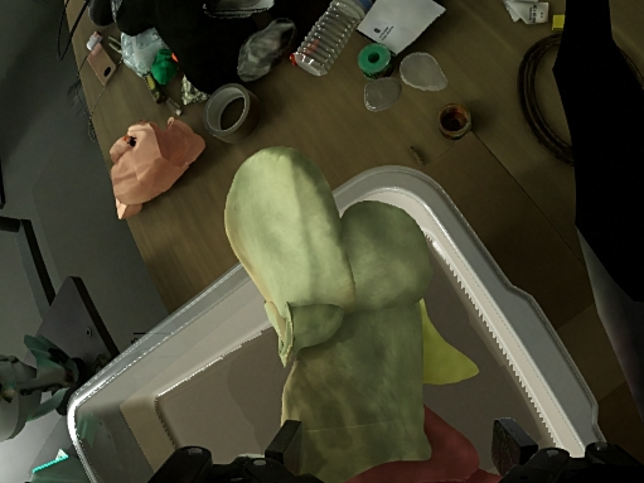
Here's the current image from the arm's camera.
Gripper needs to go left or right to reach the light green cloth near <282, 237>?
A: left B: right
A
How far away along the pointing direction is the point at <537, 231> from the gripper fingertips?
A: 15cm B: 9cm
B
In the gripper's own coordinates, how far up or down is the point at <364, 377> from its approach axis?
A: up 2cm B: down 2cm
A
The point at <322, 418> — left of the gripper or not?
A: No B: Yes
B
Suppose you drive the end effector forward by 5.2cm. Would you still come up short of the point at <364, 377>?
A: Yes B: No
B
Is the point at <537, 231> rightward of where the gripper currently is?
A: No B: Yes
B
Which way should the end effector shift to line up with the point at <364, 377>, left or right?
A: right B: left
B
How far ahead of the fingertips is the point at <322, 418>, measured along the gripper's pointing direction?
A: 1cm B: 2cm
A
